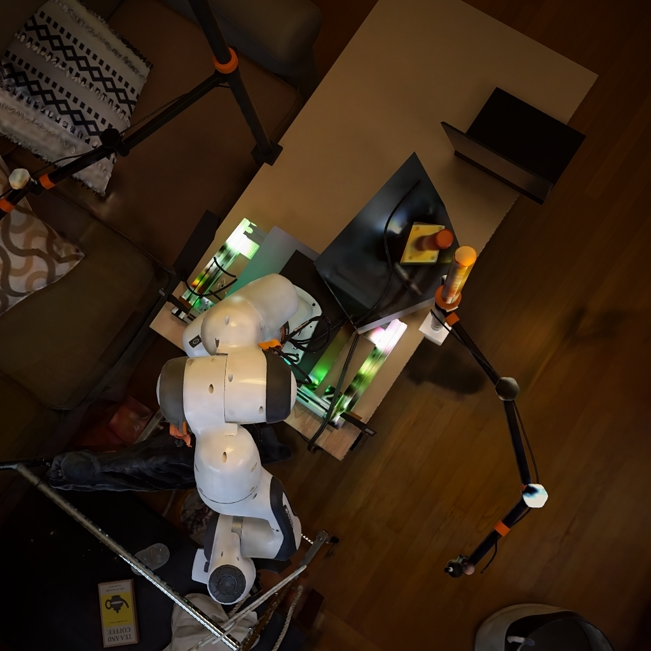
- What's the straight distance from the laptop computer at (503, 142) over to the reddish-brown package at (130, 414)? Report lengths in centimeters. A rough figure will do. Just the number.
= 159
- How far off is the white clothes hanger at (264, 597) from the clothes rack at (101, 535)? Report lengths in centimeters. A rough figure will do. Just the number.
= 42
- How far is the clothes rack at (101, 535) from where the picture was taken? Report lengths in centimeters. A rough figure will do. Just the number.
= 160
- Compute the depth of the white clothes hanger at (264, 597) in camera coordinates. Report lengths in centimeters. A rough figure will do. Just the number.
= 167
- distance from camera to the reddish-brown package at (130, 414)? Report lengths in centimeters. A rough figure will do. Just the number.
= 248
